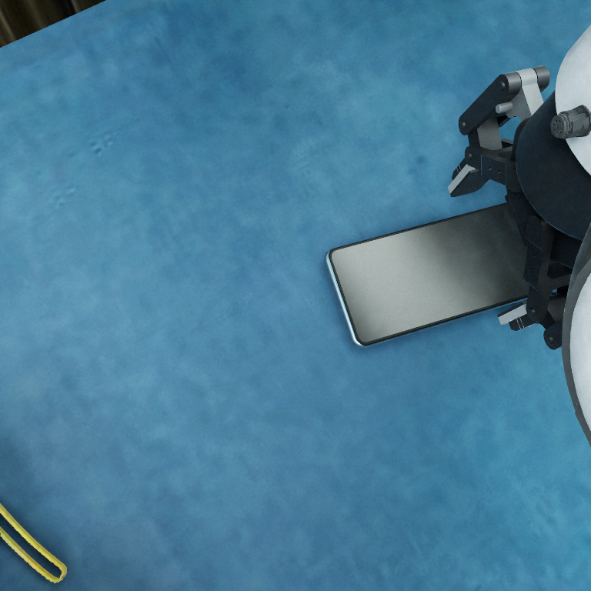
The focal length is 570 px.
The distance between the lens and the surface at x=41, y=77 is 41.5 centimetres.
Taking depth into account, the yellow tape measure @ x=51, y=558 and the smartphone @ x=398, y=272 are 27.8 centimetres apart.
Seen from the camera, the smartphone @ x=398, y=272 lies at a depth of 39.6 centimetres.
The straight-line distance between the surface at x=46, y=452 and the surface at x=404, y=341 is 24.0 centimetres.
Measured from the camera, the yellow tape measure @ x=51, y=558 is 33.1 centimetres away.
